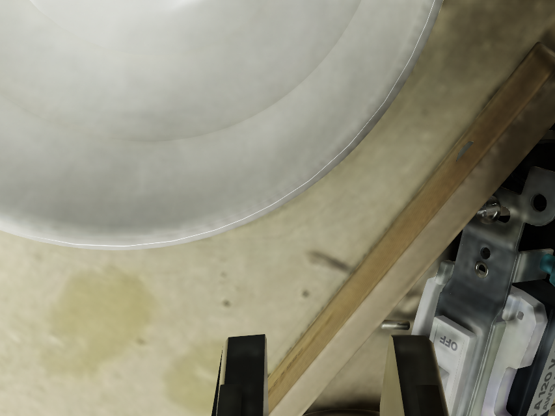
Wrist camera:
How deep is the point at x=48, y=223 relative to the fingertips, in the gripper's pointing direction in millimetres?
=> around 48 millimetres
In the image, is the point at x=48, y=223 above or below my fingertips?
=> above
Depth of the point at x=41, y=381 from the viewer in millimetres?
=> around 249 millimetres
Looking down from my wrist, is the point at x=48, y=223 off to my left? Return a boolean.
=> true
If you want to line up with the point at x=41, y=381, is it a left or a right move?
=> left
